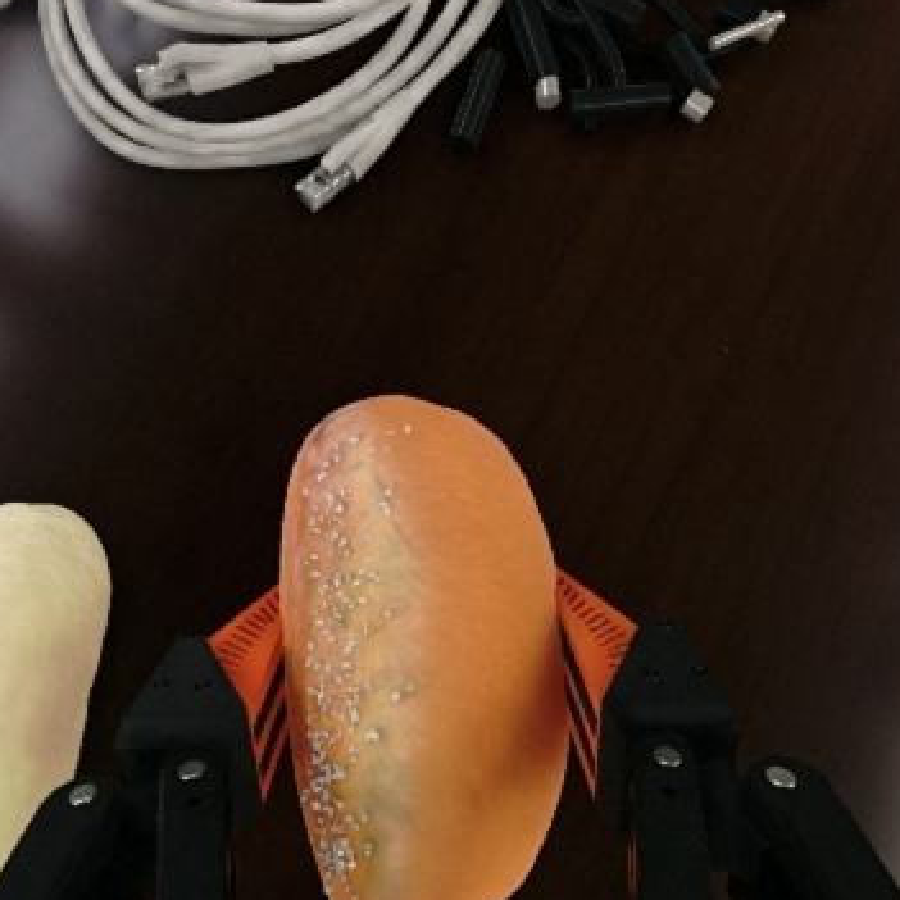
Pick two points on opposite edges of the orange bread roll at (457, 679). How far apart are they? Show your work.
Actual size ≈ 6.7 cm
Edges: (284, 693), (563, 671)
Apparent size = √((563 − 284)² + (693 − 671)²) = 280 px
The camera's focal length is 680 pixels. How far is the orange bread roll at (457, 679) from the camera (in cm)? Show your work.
Distance = focal length × actual size ÷ apparent size = 680 × 6.7 ÷ 280 = 16.3 cm
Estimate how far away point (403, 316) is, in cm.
25.4
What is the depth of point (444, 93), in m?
0.28
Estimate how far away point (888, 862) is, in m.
0.21
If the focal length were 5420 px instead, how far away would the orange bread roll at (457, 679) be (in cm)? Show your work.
Distance = focal length × actual size ÷ apparent size = 5420 × 6.7 ÷ 280 = 129.7 cm
